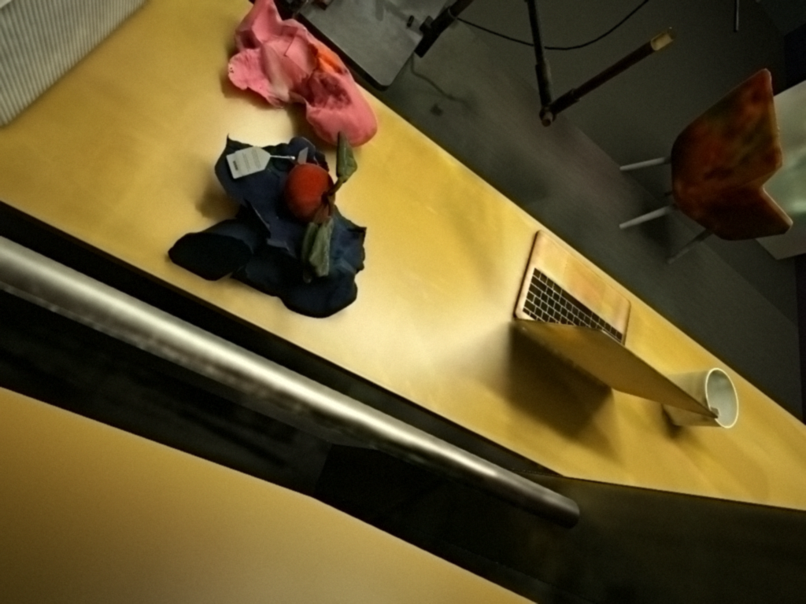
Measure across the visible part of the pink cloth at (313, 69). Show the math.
Real span ≈ 11.2 cm
Edges: (282, 108), (330, 49)
Span in the image = √((330 − 282)² + (108 − 49)²) = 76 px
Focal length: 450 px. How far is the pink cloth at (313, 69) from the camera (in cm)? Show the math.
Depth = focal length × real span ÷ span in the image = 450 × 11.2 ÷ 76 = 66.3 cm
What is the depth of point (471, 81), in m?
2.060
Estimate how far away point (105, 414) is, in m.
1.081
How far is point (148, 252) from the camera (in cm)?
55.1
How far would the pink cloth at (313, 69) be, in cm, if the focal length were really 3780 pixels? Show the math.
Depth = focal length × real span ÷ span in the image = 3780 × 11.2 ÷ 76 = 557.1 cm
